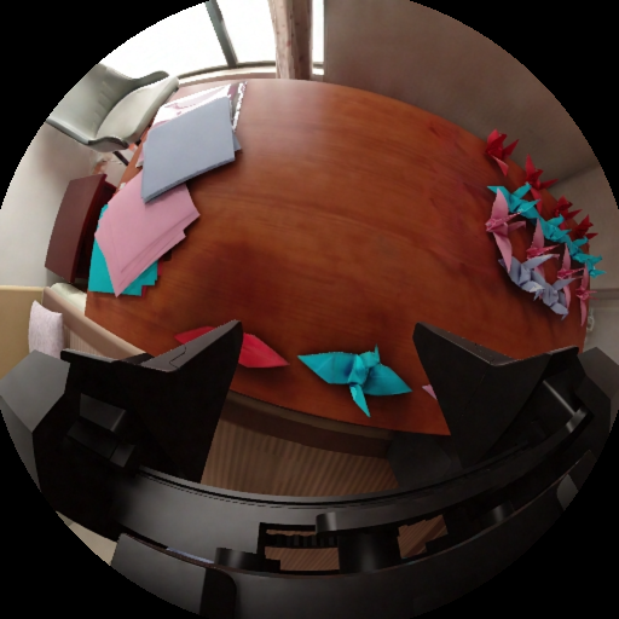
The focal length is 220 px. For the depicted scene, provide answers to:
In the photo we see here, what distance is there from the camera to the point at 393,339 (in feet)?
0.776

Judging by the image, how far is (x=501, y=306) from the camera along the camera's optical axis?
22.9 centimetres

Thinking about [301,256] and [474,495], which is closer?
[474,495]

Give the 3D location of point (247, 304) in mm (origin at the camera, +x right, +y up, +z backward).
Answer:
(-69, 6, -242)

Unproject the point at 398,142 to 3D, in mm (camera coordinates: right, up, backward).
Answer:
(122, 230, -230)

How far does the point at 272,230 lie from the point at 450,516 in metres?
0.263

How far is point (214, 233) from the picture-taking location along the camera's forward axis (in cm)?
24.2

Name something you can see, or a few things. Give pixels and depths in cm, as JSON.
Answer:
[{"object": "pink origami crane", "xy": [499, 223], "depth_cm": 20.2}, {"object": "teal origami crane", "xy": [352, 368], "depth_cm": 22.7}, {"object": "plastic wrapper", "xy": [197, 99], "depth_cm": 23.6}, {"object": "light blue paper sheet", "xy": [172, 158], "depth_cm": 22.7}, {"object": "pink paper sheet", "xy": [126, 220], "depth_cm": 23.9}, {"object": "chair", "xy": [133, 128], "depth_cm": 49.8}]

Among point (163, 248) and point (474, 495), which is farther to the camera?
point (163, 248)

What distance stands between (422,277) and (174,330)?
0.307 m

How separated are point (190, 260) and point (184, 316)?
0.069 m

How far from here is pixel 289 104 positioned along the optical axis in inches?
9.25

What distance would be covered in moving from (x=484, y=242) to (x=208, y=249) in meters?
0.357

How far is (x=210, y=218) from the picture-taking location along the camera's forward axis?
242 millimetres

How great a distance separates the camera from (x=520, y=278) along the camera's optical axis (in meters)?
0.217

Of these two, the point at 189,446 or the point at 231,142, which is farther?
the point at 231,142

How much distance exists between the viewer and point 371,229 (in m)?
0.235

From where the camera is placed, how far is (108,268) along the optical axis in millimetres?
242
